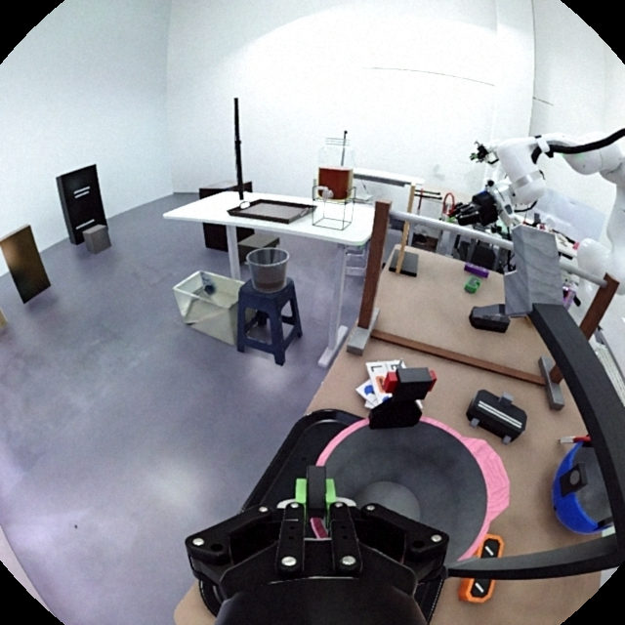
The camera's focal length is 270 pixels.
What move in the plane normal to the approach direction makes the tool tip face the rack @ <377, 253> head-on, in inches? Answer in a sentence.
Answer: The in-plane displacement between the gripper axis and the rack @ <377, 253> amounts to 4.3 inches to the right and 10.8 inches up.
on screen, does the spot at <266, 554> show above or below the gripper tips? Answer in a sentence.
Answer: In the photo, the spot at <266, 554> is below the gripper tips.
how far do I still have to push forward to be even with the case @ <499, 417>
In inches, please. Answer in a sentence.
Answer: The axial distance from the jaws to the case @ <499, 417> is 7.1 inches.
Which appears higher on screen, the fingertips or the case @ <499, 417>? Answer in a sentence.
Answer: The case @ <499, 417> is higher in the 2D image.
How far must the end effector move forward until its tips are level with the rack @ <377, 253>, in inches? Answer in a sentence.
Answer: Along the tool axis, the rack @ <377, 253> sits beyond the tool tip by 9.5 inches.
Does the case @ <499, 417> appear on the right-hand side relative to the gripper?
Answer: yep
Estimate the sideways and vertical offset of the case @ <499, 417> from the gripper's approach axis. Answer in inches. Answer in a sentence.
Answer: The alignment correction needed for the case @ <499, 417> in the gripper's frame is 12.0 inches to the right and 0.4 inches down.
